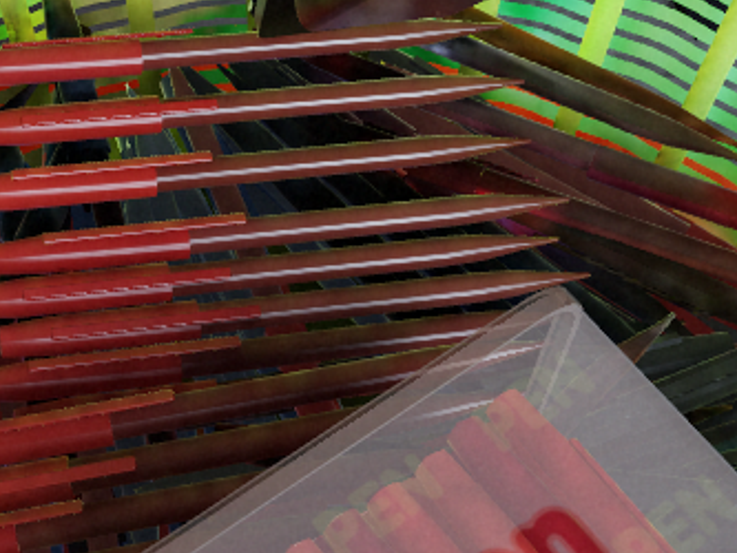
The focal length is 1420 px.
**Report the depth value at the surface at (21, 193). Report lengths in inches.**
approximately 12.8 inches

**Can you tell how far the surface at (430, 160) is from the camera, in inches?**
approximately 14.0 inches

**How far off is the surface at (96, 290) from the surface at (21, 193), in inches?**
approximately 1.2 inches

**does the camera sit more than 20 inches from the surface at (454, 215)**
no

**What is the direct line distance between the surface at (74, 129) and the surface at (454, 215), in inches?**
approximately 3.7 inches

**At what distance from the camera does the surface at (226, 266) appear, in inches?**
approximately 12.8 inches

